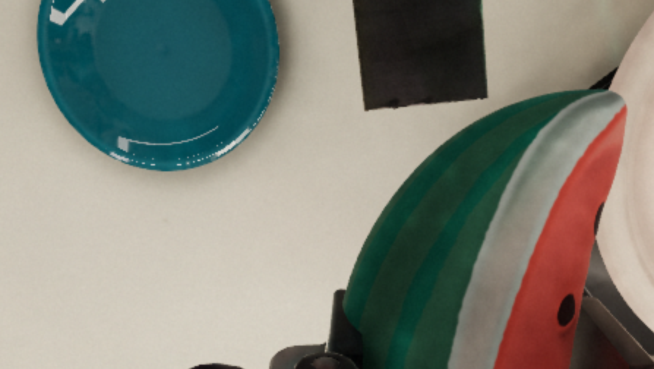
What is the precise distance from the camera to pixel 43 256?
29.6 cm

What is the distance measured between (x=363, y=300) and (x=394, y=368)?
0.053ft

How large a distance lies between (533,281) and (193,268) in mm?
194

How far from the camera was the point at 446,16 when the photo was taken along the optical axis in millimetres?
255

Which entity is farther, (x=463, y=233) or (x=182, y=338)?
(x=182, y=338)

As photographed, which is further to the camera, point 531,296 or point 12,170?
point 12,170

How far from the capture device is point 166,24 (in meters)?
0.264

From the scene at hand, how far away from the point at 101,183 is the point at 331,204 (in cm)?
10.2

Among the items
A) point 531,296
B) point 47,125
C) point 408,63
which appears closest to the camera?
point 531,296

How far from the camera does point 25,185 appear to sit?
0.949ft

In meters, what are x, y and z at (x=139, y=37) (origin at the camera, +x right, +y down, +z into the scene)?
(-0.076, -0.060, 0.266)

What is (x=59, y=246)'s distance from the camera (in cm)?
29.4

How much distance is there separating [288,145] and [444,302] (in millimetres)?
158

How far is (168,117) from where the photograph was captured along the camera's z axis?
272 mm

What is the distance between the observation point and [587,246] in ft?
0.440

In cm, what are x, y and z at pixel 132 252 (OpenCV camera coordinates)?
(-8.8, 3.1, 29.1)

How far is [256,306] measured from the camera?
29.1 cm
